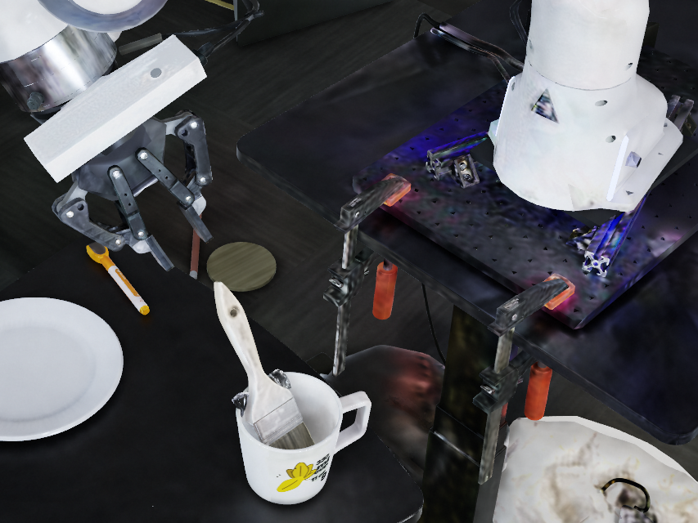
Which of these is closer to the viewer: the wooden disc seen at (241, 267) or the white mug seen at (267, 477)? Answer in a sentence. Between the white mug seen at (267, 477) and the wooden disc seen at (241, 267), the nearer to the camera turns out to be the white mug.
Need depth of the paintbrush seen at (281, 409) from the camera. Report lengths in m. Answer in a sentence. Seen from the camera, the paintbrush seen at (281, 409) lies at a depth of 1.28 metres.
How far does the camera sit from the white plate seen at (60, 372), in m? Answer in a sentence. The white plate seen at (60, 372) is at a depth of 1.39 metres.
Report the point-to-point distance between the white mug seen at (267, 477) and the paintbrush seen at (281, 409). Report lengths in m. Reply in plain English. Straight-line distance, the white mug seen at (267, 477) to the paintbrush seen at (281, 409): 0.06 metres.
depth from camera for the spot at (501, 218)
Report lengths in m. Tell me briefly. The depth of the spot at (501, 218) is 1.47 metres.
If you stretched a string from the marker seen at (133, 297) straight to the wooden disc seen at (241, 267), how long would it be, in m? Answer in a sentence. The straight-line distance between the marker seen at (133, 297) and the wooden disc seen at (241, 267) is 1.07 metres.
